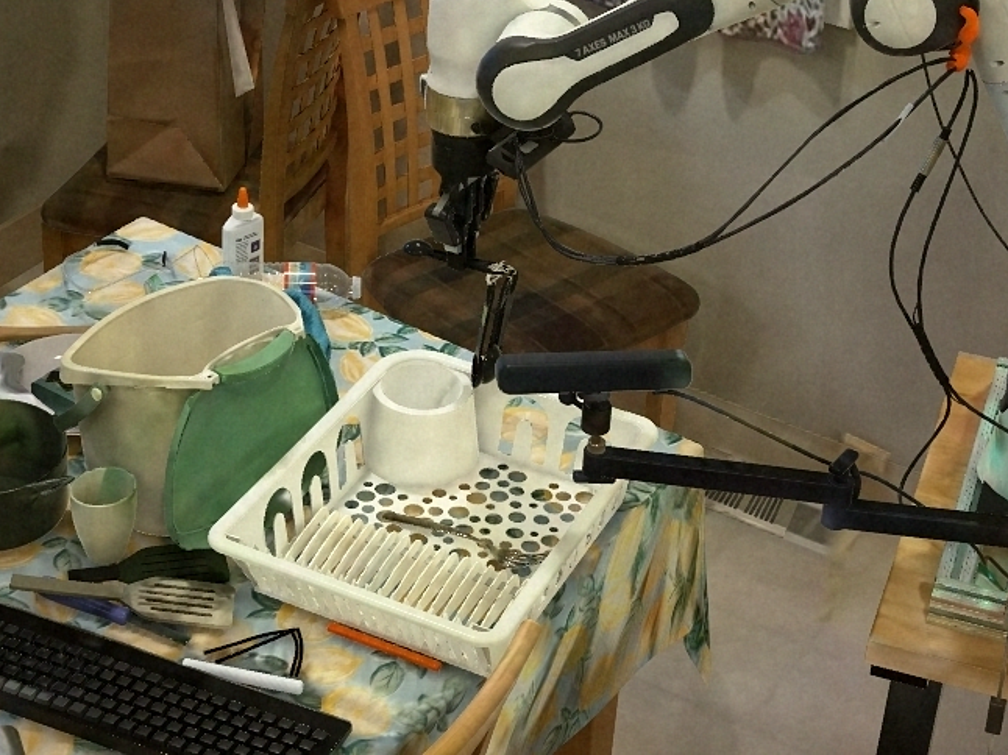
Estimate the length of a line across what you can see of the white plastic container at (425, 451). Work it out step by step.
Physical size: about 33.3 cm
Opposite edges: (315, 424), (552, 598)
Apparent size = sqrt((552 - 315)^2 + (598 - 424)^2) = 294 px
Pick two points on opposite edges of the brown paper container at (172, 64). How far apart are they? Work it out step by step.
Physical size: about 26.6 cm
Opposite edges: (107, 44), (261, 48)
Apparent size = sqrt((261 - 107)^2 + (48 - 44)^2) = 154 px
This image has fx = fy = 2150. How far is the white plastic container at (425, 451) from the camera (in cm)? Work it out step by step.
Depth = focal length * physical size / apparent size = 2150 * 33.3 / 294 = 243.5 cm
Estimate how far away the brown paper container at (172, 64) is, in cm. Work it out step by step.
Depth = focal length * physical size / apparent size = 2150 * 26.6 / 154 = 371.4 cm
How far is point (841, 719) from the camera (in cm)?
333.2
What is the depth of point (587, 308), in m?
3.47
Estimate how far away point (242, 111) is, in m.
3.78
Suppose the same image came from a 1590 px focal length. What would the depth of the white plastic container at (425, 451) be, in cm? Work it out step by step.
Depth = focal length * physical size / apparent size = 1590 * 33.3 / 294 = 180.1 cm
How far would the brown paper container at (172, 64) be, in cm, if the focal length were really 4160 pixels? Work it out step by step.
Depth = focal length * physical size / apparent size = 4160 * 26.6 / 154 = 718.5 cm
